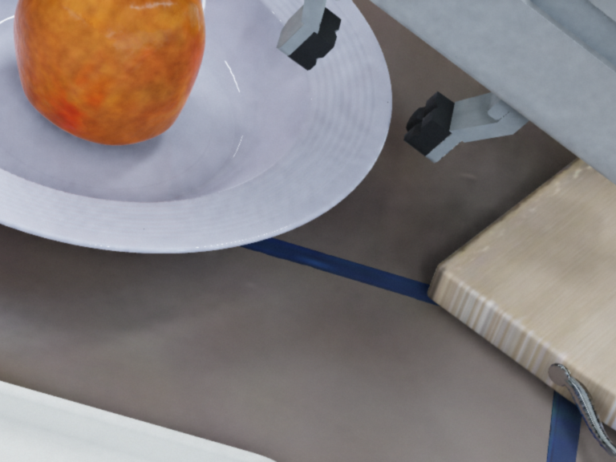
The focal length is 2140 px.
(1) How far from the camera would you say point (487, 431) is?
Solution: 75.8cm
(2) What's the camera's distance to point (179, 126)?
Solution: 82.8cm
(3) Let me know the depth of point (593, 73).
Solution: 75.5cm
